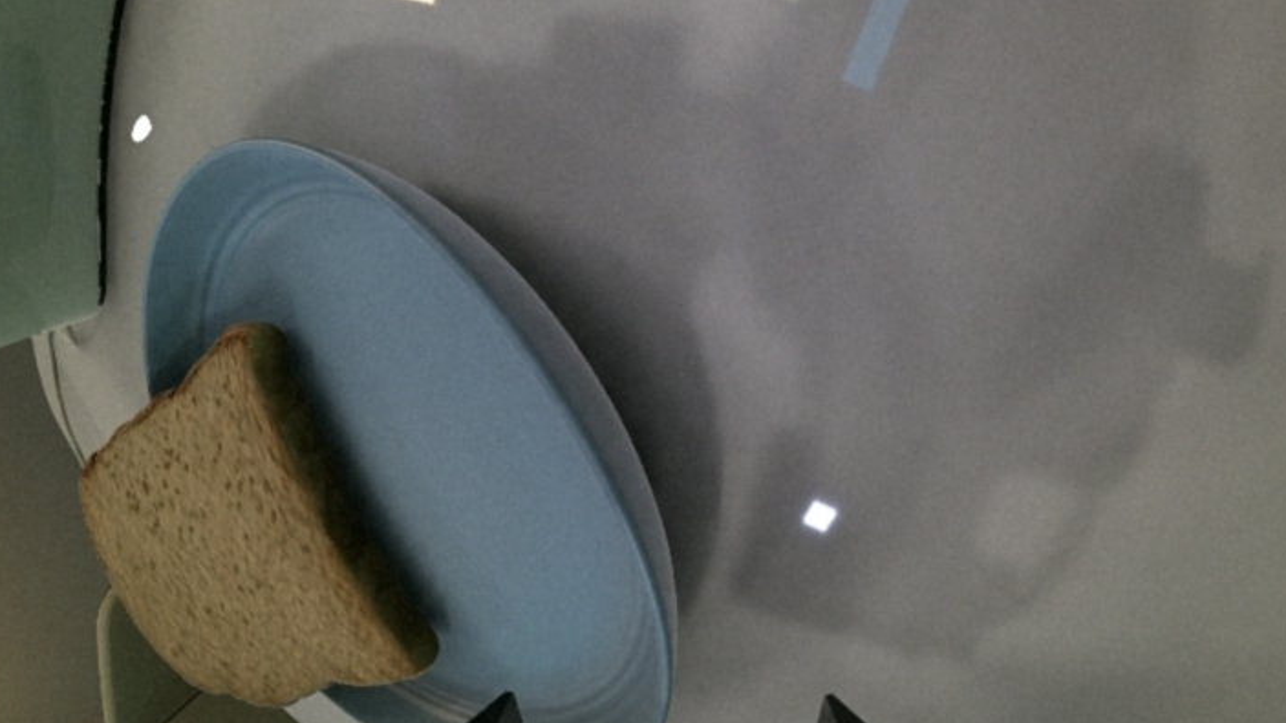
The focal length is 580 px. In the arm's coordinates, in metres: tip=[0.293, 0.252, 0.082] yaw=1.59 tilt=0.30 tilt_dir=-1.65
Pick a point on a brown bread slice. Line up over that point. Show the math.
Brown bread slice: at (203, 568)
Where the gripper would land: (727, 568)
Gap right in the picture ≈ -0.169 m
Gap up in the picture ≈ -0.029 m
Picture right, in the arm's axes = (cos(yaw), sin(yaw)) = (cos(1.59), sin(1.59)) = (-0.019, 1.000)
Picture up, in the arm's axes = (-sin(yaw), cos(yaw)) = (-1.000, -0.019)
Move = gap right × picture right + gap up × picture up = -0.169 × (-0.019, 1.000) + (-0.029) × (-1.000, -0.019) = (0.032, -0.168) m
Goal = tip + move = (0.293, 0.252) + (0.032, -0.168) = (0.325, 0.084) m
Length of the move = √(0.032² + (-0.168)²) = 0.171 m
Lined up already (within 0.02 m)? 0.171 ≥ 0.02, so no
